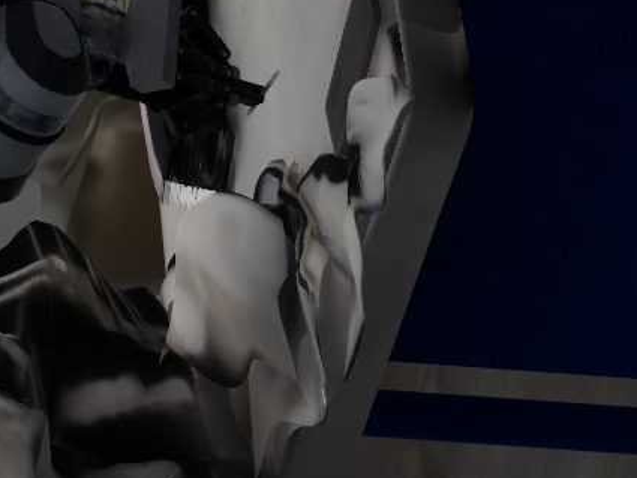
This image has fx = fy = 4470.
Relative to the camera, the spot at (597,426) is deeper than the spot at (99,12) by 0.88 m.
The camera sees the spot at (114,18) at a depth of 3.97 m.
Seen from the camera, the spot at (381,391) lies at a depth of 4.80 m.
